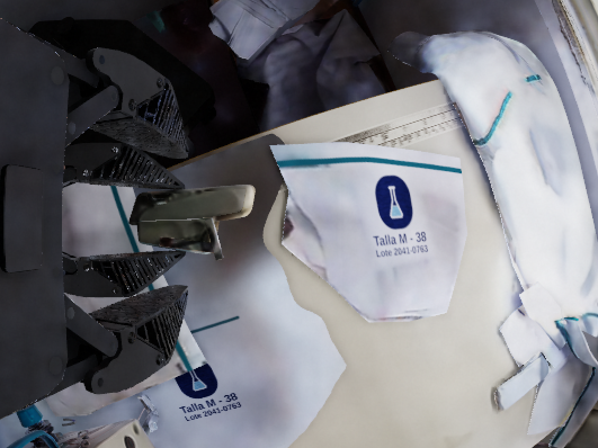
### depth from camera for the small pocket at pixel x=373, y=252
about 333 millimeters

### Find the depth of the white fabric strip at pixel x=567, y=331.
about 351 millimeters

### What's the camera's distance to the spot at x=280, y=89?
about 639 millimeters

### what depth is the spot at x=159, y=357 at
about 137 millimeters

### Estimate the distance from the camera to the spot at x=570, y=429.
about 371 millimeters

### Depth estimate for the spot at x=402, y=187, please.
about 336 millimeters

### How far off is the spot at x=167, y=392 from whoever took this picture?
about 308 millimeters

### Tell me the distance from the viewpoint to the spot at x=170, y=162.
about 874 millimeters

